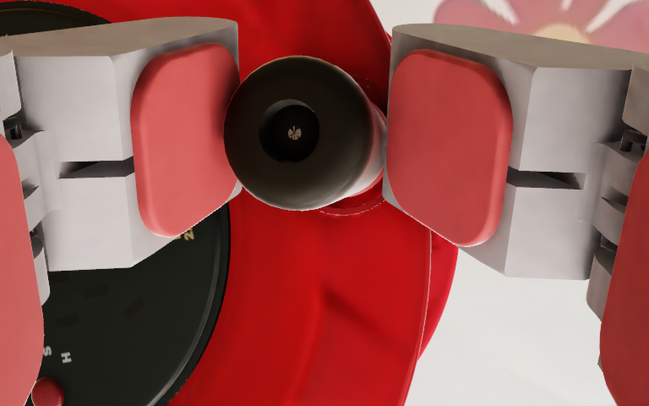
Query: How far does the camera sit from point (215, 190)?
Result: 4.9 inches.
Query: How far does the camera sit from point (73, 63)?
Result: 3.7 inches.
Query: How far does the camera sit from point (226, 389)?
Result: 6.9 inches.
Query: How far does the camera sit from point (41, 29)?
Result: 7.4 inches.
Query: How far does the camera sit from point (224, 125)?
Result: 4.6 inches.
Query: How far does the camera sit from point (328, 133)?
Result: 4.4 inches.
